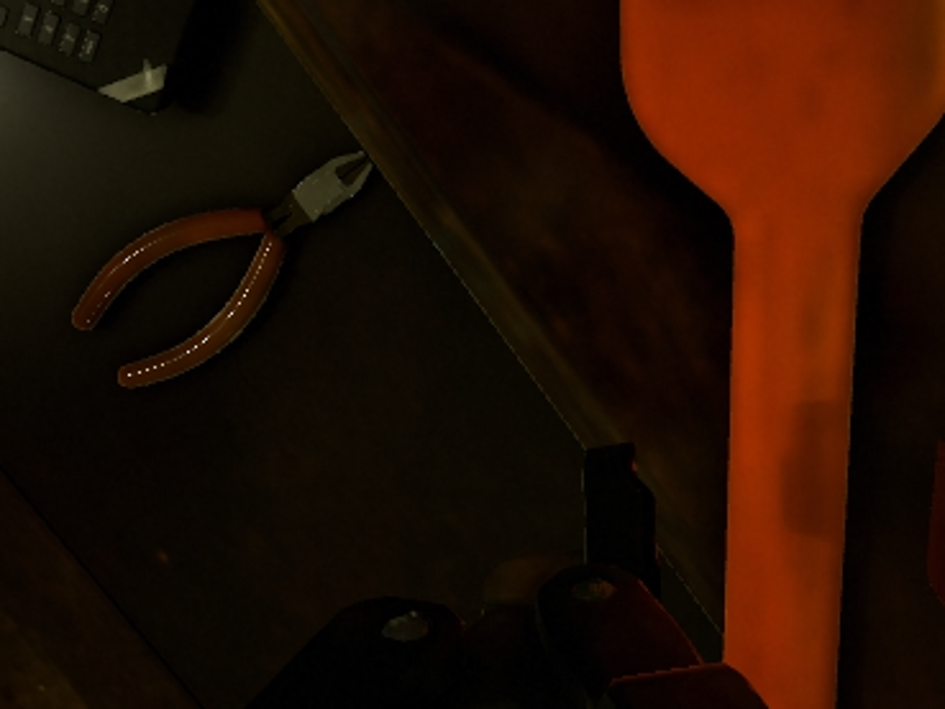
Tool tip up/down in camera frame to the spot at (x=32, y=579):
Down
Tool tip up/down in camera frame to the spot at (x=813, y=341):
Up
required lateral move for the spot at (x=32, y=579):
Left
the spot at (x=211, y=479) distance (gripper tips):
14.1 inches
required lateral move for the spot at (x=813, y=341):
Right
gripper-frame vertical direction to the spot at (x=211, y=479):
Down
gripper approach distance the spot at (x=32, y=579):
11.4 inches
